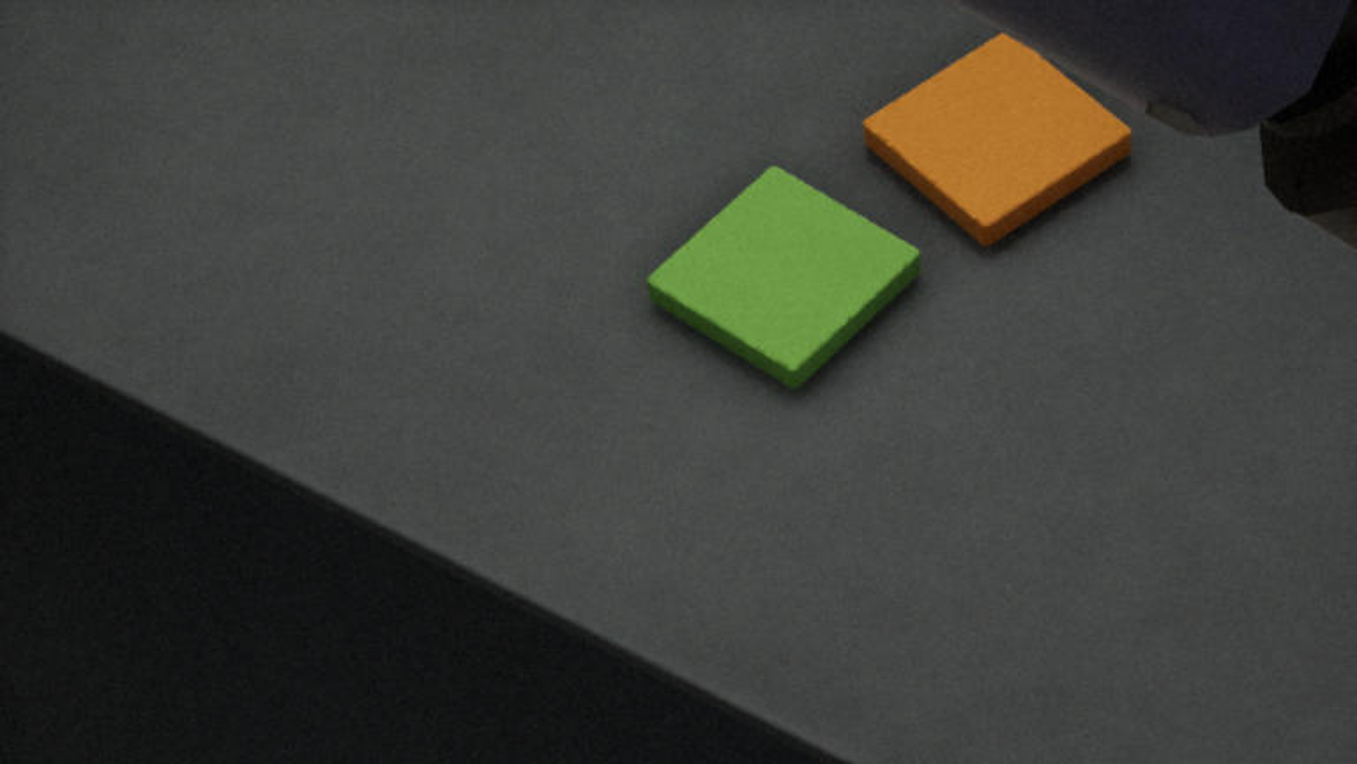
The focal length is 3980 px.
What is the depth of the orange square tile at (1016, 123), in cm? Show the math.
Actual size ≈ 2.7 cm
Edge pixels: (917, 189), (1076, 84)
Size in pixels = √((1076 − 917)² + (189 − 84)²) = 191 px
Depth = focal length × actual size ÷ size in pixels = 3980 × 2.7 ÷ 191 = 56.3 cm
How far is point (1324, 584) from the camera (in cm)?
49.3
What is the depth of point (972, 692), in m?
0.488
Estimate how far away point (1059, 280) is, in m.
0.529
